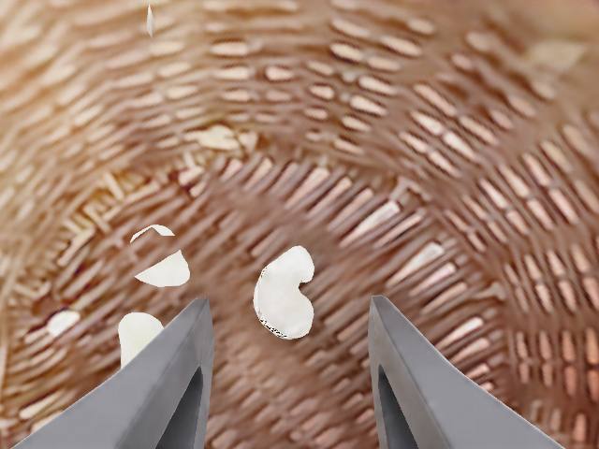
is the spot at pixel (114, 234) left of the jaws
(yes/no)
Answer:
Yes.
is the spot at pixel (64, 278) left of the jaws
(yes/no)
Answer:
Yes.
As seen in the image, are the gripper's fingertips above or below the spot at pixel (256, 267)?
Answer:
Below.
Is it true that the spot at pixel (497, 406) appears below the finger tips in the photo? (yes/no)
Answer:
Yes.
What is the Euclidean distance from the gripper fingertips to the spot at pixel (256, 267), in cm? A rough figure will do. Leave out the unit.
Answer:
2
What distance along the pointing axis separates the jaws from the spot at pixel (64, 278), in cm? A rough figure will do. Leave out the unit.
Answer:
2
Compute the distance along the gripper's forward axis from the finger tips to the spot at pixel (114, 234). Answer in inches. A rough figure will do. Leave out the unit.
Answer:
1
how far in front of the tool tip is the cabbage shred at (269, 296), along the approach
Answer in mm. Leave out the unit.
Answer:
14
